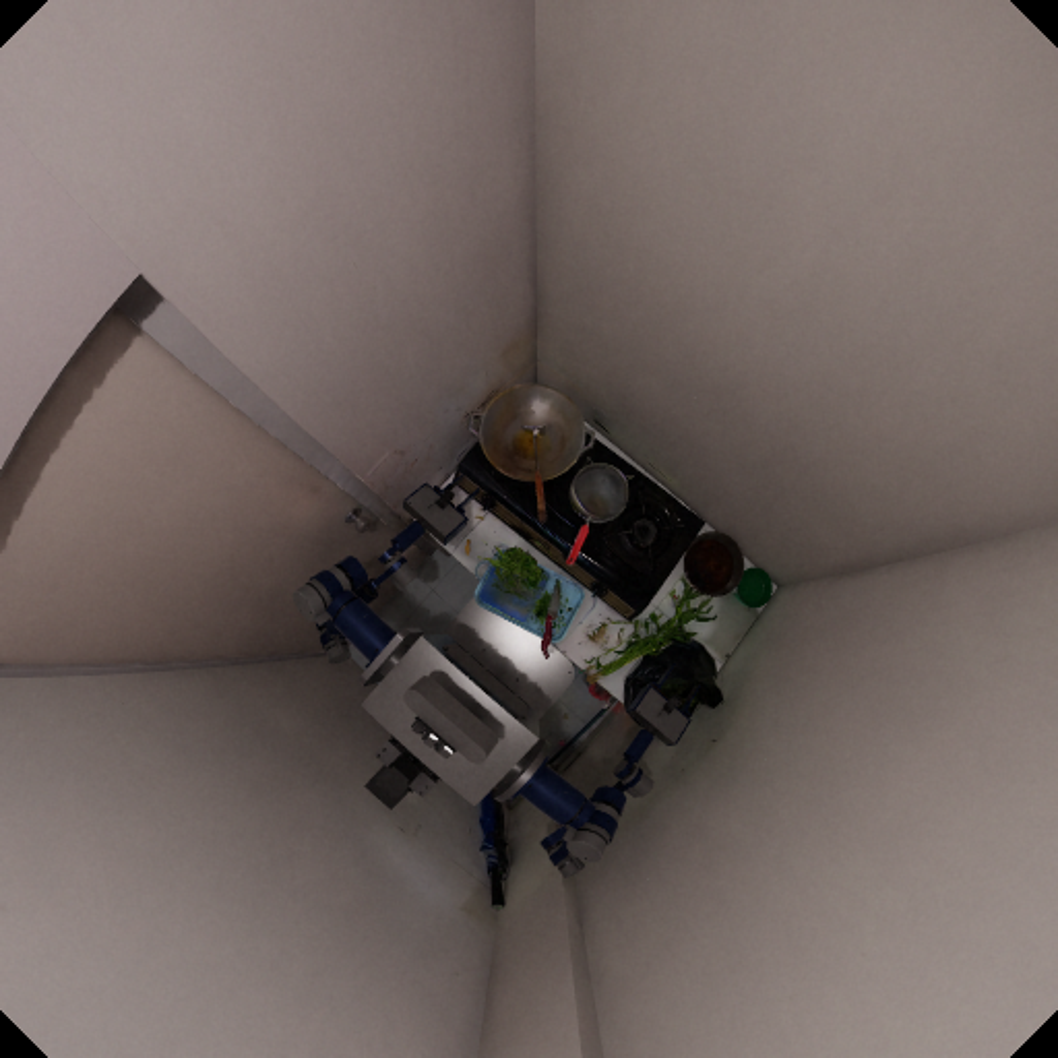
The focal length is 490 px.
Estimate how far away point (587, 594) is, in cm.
149.9
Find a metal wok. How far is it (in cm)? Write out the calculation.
Pixel: (505, 434)
Edge pixels: (490, 460), (574, 404)
Span in the image = sqrt((574 - 490)^2 + (460 - 404)^2) = 101 px
True span ≈ 29.4 cm
Distance = focal length * true span / span in the image = 490 * 29.4 / 101 = 142.6 cm
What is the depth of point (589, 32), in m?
0.42
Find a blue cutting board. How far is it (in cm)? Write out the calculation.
Pixel: (513, 594)
Edge pixels: (486, 580), (535, 603)
Span in the image = sqrt((535 - 486)^2 + (603 - 580)^2) = 54 px
True span ≈ 16.3 cm
Distance = focal length * true span / span in the image = 490 * 16.3 / 54 = 147.9 cm
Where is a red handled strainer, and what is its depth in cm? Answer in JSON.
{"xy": [602, 486], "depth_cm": 138.2}
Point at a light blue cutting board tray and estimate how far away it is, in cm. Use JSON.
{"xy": [575, 602], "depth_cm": 148.7}
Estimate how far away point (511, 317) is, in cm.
112.9
